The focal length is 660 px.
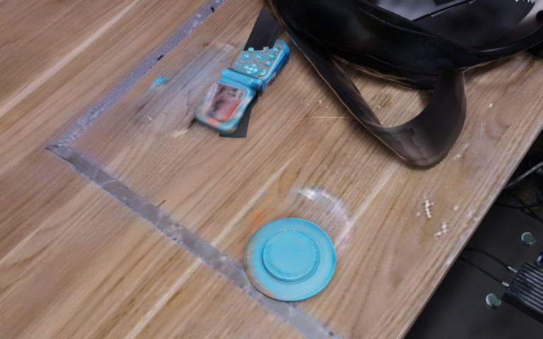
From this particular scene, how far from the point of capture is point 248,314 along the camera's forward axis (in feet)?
2.202

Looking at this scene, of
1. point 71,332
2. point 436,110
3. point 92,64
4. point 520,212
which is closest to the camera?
point 71,332

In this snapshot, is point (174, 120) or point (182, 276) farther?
point (174, 120)

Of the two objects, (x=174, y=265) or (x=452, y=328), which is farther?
(x=452, y=328)

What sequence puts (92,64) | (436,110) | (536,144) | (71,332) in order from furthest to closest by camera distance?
(536,144) > (92,64) > (436,110) > (71,332)

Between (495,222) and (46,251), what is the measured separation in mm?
1290

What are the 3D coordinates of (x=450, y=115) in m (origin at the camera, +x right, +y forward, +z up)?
(0.206, 0.758, 0.063)

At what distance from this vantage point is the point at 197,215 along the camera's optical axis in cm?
74.0

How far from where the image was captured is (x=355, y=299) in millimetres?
676

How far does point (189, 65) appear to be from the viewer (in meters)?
0.871

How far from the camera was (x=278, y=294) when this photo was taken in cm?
67.2

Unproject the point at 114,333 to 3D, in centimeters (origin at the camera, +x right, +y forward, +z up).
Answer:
(-15.9, 66.5, -16.7)

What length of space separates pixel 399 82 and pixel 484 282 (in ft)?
3.110

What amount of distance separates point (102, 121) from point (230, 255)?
0.828ft

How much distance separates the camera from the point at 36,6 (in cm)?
94.7

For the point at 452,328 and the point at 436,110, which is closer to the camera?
the point at 436,110

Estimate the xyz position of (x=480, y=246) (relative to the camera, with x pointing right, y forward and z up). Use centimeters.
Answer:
(53.1, 166.7, -19.7)

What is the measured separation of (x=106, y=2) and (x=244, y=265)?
1.559ft

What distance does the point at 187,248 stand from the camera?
0.717m

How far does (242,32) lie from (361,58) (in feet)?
0.631

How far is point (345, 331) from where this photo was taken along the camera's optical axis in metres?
0.658

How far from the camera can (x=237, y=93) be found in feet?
2.691

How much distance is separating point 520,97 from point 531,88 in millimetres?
21
